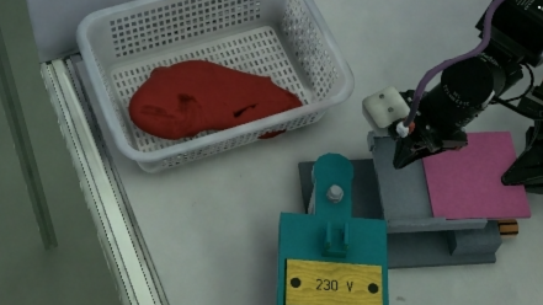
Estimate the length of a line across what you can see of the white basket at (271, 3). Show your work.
Real size: about 35.4 cm
Edges: (97, 100), (328, 27)
Size in pixels = sqrt((328 - 97)^2 + (100 - 27)^2) = 242 px
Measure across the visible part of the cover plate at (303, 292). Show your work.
Real size: about 11.5 cm
Edges: (287, 282), (381, 289)
Size in pixels = sqrt((381 - 287)^2 + (289 - 282)^2) = 94 px
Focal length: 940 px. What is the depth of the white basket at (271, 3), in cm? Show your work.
Distance from the camera = focal length * real size / size in pixels = 940 * 35.4 / 242 = 137.5 cm
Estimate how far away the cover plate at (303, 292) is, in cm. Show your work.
Distance from the camera = focal length * real size / size in pixels = 940 * 11.5 / 94 = 115.0 cm
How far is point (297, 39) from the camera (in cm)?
144.5
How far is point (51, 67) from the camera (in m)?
1.464
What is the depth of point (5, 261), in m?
2.071
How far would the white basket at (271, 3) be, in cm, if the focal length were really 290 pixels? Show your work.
Distance from the camera = focal length * real size / size in pixels = 290 * 35.4 / 242 = 42.4 cm
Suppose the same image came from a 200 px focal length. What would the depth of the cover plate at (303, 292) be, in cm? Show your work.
Distance from the camera = focal length * real size / size in pixels = 200 * 11.5 / 94 = 24.5 cm
